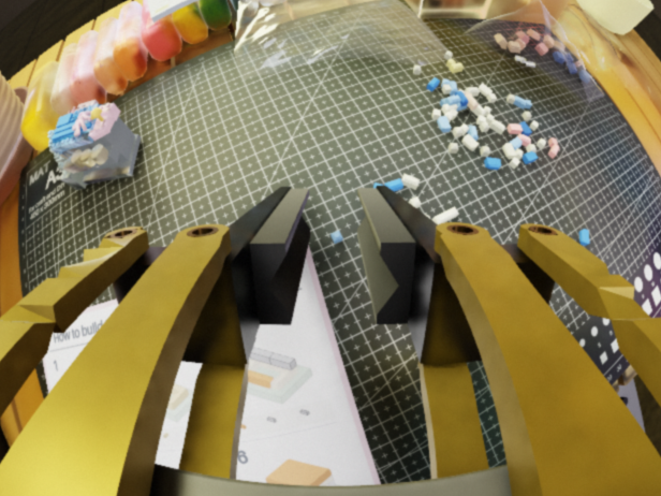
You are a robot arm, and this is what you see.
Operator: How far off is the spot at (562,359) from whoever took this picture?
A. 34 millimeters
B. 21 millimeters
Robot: B
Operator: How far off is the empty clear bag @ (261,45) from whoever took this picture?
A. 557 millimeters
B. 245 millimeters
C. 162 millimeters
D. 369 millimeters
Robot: C
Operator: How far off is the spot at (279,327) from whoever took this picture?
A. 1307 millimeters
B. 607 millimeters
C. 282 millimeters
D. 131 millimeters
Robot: D
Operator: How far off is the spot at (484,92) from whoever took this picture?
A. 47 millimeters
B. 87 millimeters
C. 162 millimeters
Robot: C
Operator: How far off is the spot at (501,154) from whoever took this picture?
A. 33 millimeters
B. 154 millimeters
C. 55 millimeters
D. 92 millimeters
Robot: B
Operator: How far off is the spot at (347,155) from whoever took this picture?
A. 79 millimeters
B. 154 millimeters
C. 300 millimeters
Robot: B
